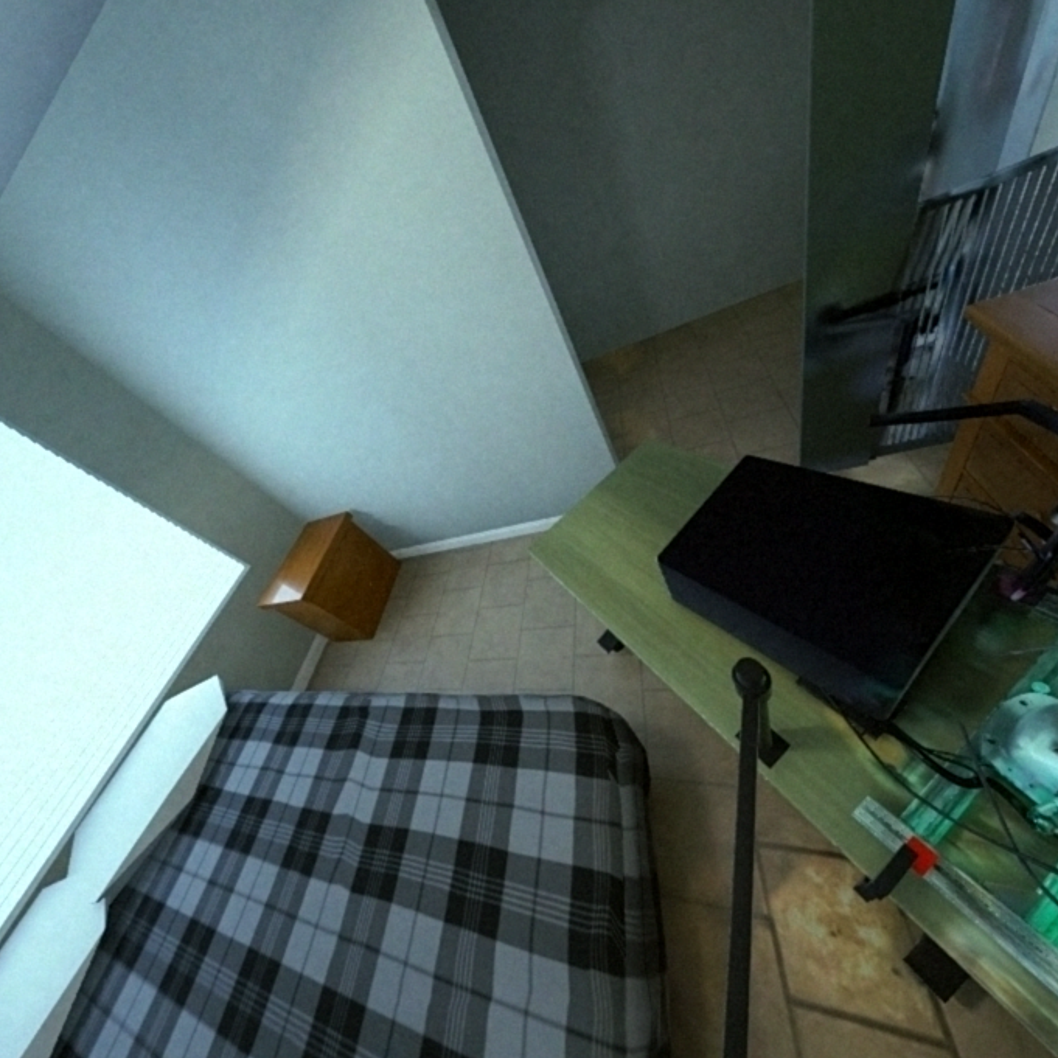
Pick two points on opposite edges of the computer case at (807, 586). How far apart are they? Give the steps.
Actual size ≈ 40.0 cm
Edges: (765, 656), (872, 483)
Size in pixels = √((872 - 765)² + (656 - 483)²) = 203 px
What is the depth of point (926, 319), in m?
1.329
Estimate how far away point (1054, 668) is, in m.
0.613
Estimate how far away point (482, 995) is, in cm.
79.4
